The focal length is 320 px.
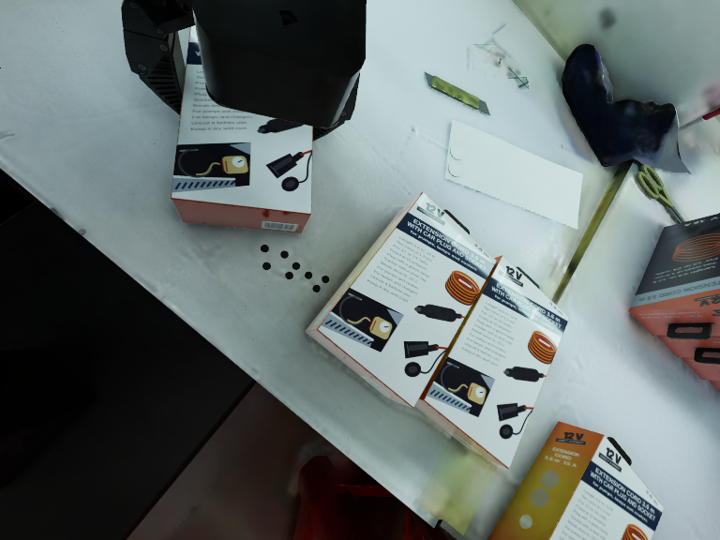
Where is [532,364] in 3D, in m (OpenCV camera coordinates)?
(0.162, 0.089, 0.301)

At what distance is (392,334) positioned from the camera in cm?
25.9

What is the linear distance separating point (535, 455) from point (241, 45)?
41.8 cm

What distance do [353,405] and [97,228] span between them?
25.5 centimetres

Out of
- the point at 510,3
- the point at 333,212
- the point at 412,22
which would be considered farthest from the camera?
the point at 510,3

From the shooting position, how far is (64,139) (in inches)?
9.99

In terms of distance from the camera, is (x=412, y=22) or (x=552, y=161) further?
(x=552, y=161)

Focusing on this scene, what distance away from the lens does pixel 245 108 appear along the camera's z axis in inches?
4.26

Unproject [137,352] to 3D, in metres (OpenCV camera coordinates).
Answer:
(-0.444, 0.164, 0.637)

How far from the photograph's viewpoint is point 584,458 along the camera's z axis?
0.300 metres

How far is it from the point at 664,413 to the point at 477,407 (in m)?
0.322

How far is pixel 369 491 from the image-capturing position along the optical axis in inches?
33.66

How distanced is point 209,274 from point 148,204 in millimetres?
75

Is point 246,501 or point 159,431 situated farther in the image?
point 246,501

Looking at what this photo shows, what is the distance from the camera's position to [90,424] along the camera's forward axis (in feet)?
1.937

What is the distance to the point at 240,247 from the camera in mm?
282

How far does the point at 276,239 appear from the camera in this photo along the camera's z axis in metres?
0.295
